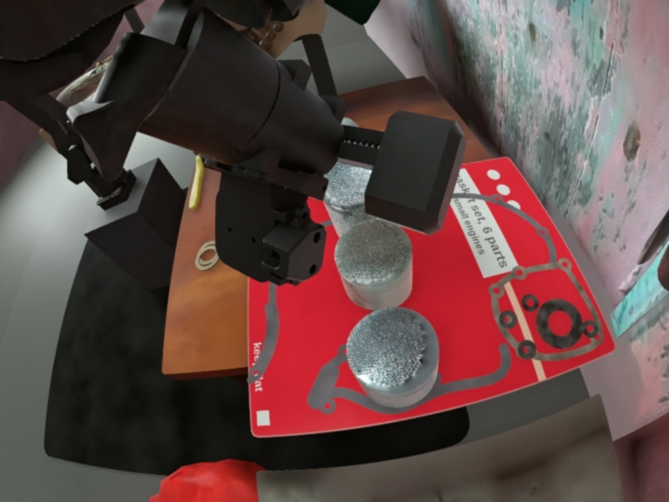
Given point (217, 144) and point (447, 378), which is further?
point (447, 378)

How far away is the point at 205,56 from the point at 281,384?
23.0 cm

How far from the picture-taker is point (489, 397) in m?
0.202

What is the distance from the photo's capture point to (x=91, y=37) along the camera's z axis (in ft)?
0.208

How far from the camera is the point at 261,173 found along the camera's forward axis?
14.5cm

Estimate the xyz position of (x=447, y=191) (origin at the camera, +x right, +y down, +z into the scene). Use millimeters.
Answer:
(56, -30, 157)

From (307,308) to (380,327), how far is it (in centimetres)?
9.3

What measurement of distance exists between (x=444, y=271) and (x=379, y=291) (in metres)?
0.077

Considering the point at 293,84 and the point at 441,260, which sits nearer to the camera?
the point at 293,84

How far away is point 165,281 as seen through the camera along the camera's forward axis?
0.605 m

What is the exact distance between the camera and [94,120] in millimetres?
84

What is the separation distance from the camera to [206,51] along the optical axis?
0.091 metres

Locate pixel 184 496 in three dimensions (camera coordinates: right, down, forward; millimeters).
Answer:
(-198, 322, 318)

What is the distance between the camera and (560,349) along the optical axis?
0.204 meters

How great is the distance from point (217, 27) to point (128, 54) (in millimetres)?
33

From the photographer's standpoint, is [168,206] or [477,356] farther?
[168,206]

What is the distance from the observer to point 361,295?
238mm
